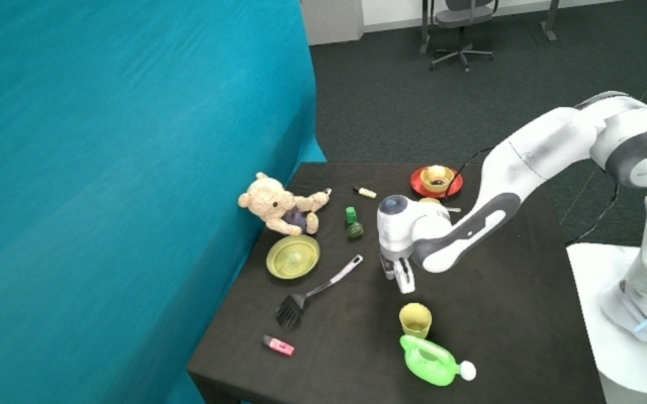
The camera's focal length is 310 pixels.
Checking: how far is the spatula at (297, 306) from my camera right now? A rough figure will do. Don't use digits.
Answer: Ninety-one centimetres.
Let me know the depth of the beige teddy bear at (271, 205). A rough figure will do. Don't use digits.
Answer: One hundred three centimetres.
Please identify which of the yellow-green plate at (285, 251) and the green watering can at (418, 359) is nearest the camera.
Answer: The green watering can.
